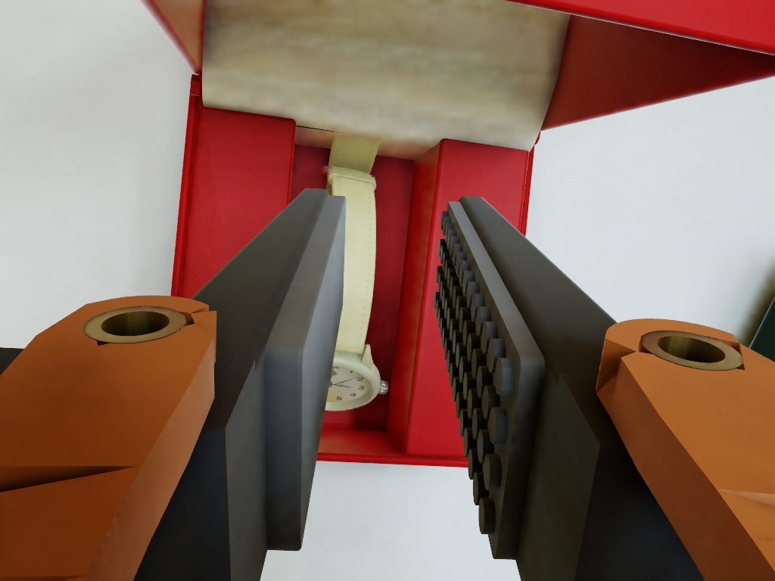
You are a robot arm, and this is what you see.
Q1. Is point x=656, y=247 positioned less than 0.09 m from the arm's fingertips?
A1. no

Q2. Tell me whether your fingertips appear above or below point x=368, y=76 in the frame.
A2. The fingertips appear below point x=368, y=76 in the frame.

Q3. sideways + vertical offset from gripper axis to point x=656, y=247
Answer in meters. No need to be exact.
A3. Go 0.10 m right and 0.04 m down.

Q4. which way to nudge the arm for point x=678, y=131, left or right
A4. Hmm, right.

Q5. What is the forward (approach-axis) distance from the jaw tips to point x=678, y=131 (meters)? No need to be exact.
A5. Around 0.15 m forward.

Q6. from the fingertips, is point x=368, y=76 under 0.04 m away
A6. no

